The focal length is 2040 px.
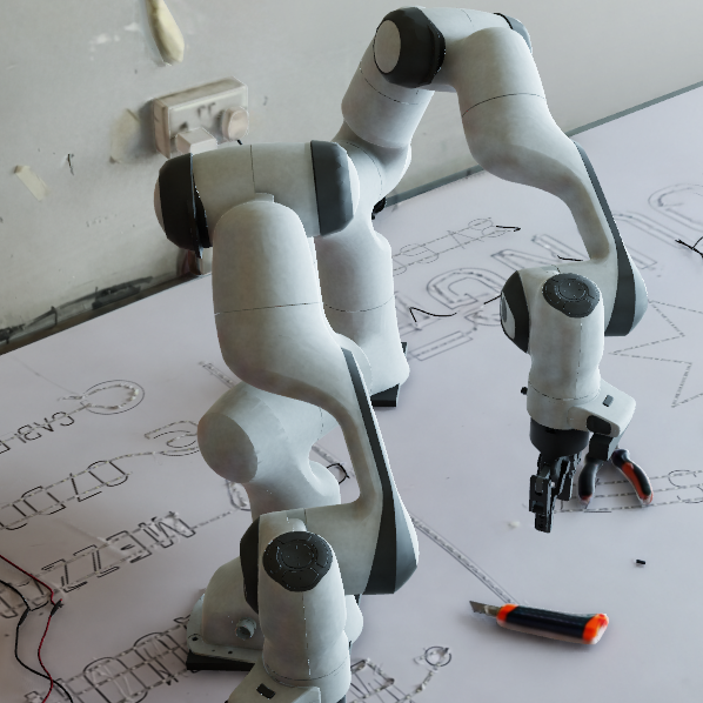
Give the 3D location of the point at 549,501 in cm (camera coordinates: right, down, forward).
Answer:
(24.6, 18.7, 252.4)

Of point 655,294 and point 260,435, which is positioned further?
point 655,294

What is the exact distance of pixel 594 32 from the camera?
12.468 feet

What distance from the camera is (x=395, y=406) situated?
3043 millimetres

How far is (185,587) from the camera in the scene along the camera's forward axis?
2.700m

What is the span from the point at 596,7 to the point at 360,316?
1.065m

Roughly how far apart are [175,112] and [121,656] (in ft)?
3.387

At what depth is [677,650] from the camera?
2.589m

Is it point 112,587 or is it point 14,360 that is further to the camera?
point 14,360

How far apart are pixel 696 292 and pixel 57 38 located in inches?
42.81

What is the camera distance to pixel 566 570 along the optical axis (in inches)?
106.40

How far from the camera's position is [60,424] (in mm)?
3066

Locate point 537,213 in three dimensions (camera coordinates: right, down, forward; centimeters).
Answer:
(32.6, -24.2, 356.0)

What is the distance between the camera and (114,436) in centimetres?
302.8

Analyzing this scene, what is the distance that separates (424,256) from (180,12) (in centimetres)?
57.8

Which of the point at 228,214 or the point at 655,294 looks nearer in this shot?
the point at 228,214

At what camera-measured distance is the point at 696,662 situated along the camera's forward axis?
2.572 m
